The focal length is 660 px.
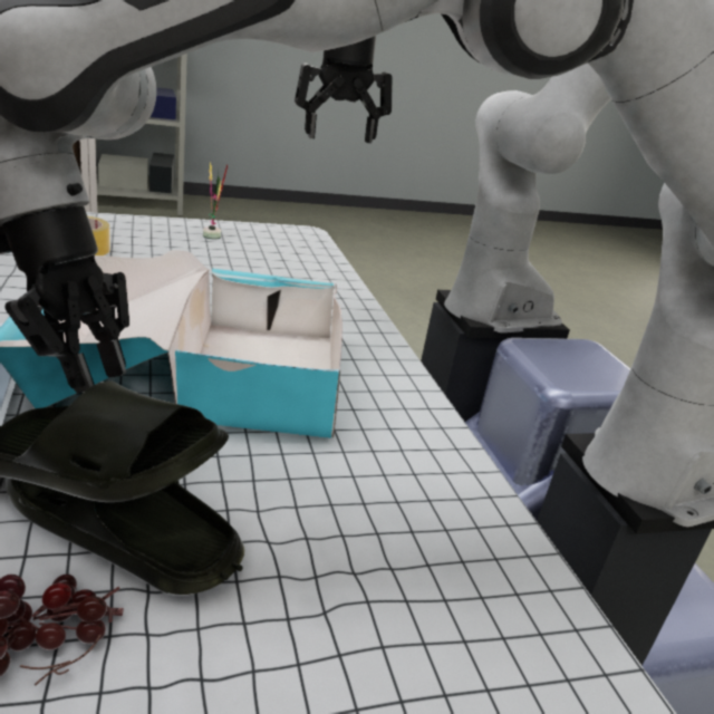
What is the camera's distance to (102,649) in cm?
52.9

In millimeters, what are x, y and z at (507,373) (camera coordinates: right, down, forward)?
(247, 27, 1089)

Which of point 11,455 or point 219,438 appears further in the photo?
point 11,455

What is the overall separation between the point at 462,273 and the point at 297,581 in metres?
0.740

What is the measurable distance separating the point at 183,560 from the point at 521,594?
1.069ft

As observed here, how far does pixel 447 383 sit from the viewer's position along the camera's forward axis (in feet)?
4.072

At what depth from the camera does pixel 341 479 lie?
30.22 inches

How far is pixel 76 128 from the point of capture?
0.545 m

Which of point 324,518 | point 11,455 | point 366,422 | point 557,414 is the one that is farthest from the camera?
point 557,414

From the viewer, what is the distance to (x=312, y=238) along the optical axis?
155.5cm

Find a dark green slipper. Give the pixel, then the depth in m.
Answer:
(94, 442), 0.585 m

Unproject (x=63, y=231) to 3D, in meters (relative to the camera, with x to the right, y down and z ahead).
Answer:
(-0.272, -0.116, 0.612)

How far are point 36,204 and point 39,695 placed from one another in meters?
0.404

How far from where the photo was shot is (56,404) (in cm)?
81.5

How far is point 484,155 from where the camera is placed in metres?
1.150

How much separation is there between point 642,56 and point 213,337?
27.29 inches

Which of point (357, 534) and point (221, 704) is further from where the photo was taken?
point (357, 534)

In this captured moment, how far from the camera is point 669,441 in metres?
0.752
